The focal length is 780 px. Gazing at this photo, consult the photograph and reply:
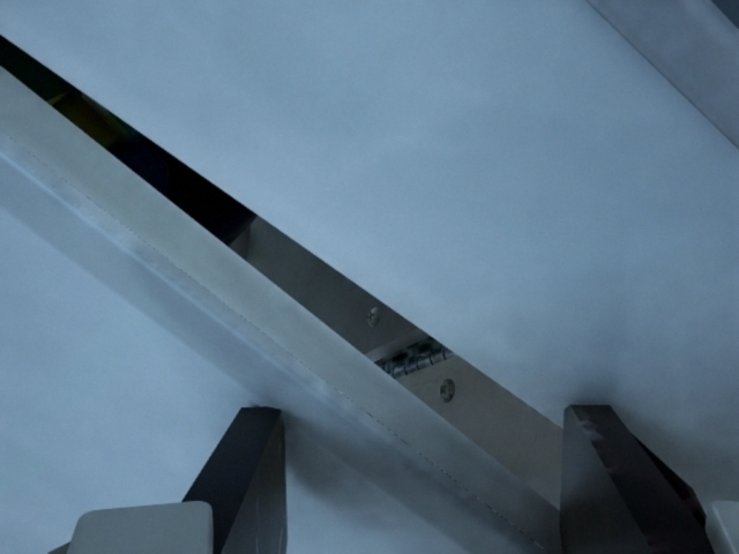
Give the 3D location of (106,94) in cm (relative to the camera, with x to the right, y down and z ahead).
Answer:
(-2.9, -2.0, 8.6)

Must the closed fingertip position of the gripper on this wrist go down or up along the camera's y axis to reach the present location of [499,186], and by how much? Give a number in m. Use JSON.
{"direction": "up", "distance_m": 0.035}

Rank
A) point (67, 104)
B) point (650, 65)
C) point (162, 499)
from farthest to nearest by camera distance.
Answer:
1. point (67, 104)
2. point (162, 499)
3. point (650, 65)

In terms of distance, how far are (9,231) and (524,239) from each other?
2.41 inches

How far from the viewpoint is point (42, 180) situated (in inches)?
3.32

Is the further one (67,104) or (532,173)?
(67,104)

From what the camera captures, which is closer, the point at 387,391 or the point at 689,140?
the point at 689,140

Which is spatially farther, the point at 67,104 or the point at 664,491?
the point at 67,104

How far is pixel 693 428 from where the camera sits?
0.101 m

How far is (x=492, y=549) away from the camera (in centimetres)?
10.8

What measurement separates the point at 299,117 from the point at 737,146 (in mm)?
41

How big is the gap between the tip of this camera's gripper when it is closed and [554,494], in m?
0.128

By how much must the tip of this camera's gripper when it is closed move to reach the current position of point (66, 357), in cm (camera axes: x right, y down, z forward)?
(-5.2, -1.4, 0.8)

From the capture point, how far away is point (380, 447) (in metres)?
0.098

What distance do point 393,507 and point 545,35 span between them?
71mm

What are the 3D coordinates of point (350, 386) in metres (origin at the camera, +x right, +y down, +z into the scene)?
(-0.002, 0.014, 0.098)

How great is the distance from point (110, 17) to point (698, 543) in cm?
7.5

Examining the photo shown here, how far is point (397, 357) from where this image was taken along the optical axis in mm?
300

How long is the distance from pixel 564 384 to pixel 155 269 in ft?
0.178

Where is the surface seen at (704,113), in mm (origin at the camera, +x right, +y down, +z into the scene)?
(27, -13, 63)

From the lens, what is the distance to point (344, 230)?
92mm

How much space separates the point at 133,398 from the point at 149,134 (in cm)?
4.6

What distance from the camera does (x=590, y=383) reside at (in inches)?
3.96

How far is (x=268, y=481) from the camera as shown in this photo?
0.302 feet

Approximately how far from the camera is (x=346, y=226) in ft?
0.299

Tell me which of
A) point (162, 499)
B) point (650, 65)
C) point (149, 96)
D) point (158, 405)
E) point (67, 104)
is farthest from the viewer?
point (67, 104)

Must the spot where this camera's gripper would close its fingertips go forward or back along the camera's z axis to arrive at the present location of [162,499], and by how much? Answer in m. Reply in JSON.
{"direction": "forward", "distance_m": 0.041}
